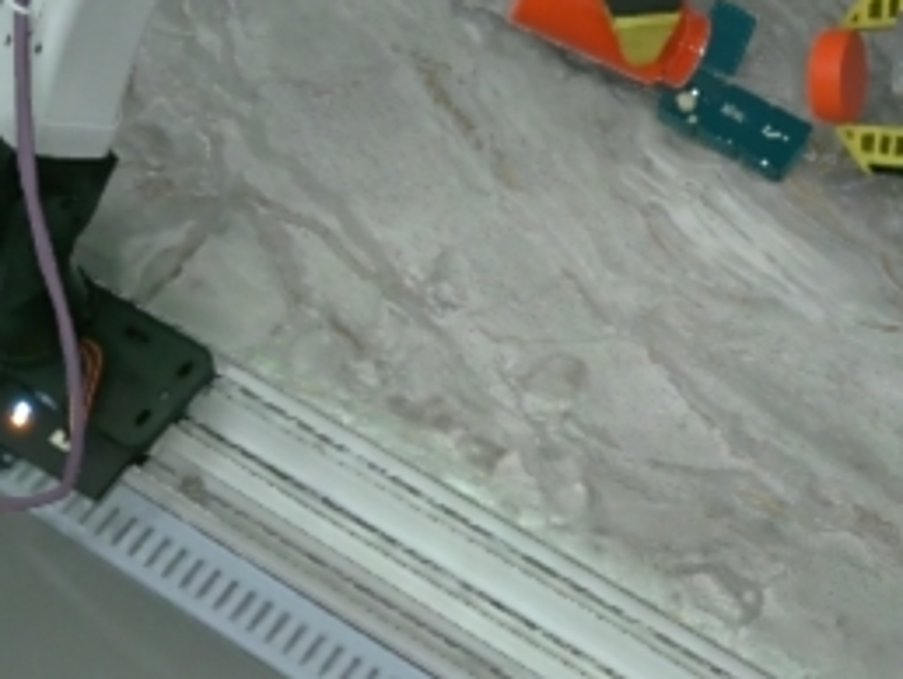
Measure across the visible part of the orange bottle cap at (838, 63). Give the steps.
Real span ≈ 4.9 cm
Opposite edges: (838, 28), (838, 121)
Apparent span = 121 - 28 = 93 px
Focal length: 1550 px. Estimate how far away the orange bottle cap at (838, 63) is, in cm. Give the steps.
Distance = focal length * real span / apparent span = 1550 * 4.9 / 93 = 81.7 cm
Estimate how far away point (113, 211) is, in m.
0.889
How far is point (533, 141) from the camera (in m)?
0.917
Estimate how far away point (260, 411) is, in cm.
84.4
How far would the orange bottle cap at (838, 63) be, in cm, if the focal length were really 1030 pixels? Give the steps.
Distance = focal length * real span / apparent span = 1030 * 4.9 / 93 = 54.3 cm
